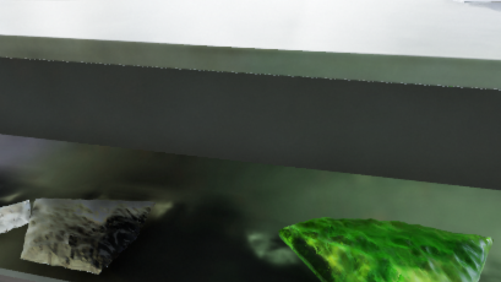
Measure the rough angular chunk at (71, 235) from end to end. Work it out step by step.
Real span ≈ 16.9 cm
Edge pixels: (25, 233), (135, 238)
Span in pixels = sqrt((135 - 25)^2 + (238 - 233)^2) = 110 px
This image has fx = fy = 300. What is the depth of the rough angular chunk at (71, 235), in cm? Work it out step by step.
Depth = focal length * real span / span in pixels = 300 * 16.9 / 110 = 46.1 cm
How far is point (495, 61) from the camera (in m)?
0.177
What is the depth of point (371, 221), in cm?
39.9
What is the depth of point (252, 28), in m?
0.250
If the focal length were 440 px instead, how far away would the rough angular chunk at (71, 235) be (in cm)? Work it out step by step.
Depth = focal length * real span / span in pixels = 440 * 16.9 / 110 = 67.6 cm
